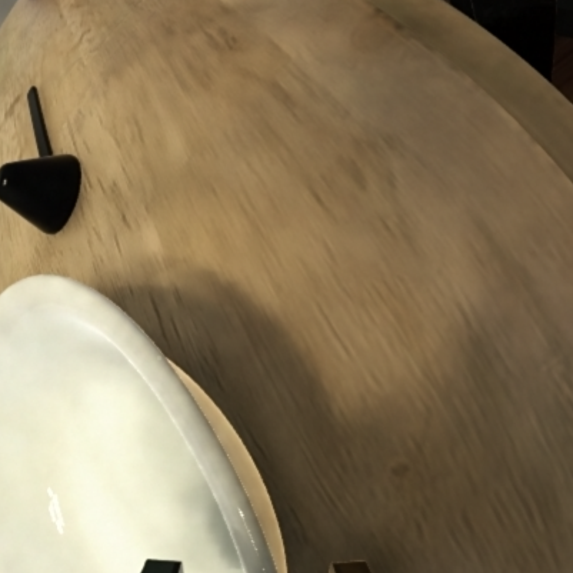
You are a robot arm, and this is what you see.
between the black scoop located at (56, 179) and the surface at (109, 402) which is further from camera black scoop located at (56, 179)
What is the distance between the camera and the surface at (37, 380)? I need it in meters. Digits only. 0.113
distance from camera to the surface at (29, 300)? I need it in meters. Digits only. 0.084
